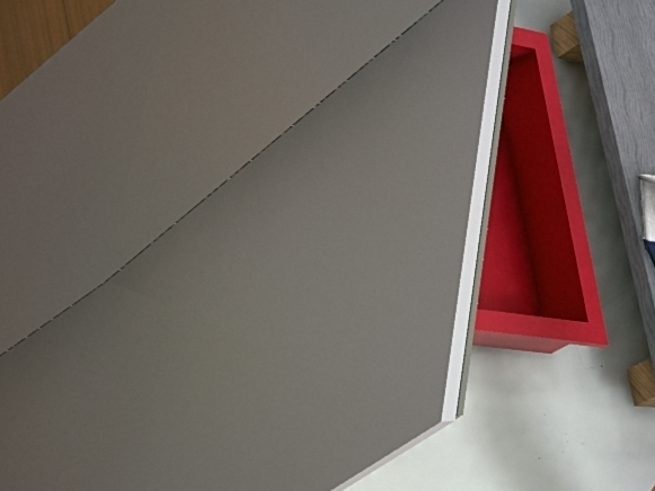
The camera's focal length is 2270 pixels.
Q: Compute the depth of the board at pixel (625, 45) in camera coordinates.
A: 2.43 m
Q: Compute the depth of pixel (371, 74) in camera coordinates.
A: 1.74 m
Q: Compute the depth of pixel (574, 212) in camera coordinates.
A: 2.30 m
Q: Compute the depth of pixel (121, 151) in camera coordinates.
A: 2.14 m
Q: Compute the depth of pixel (111, 249) in camera coordinates.
A: 2.05 m
Q: Compute the depth of pixel (140, 260) in camera coordinates.
A: 1.98 m
Q: I'm wondering how far pixel (371, 74) is from pixel (111, 249).
A: 0.41 m
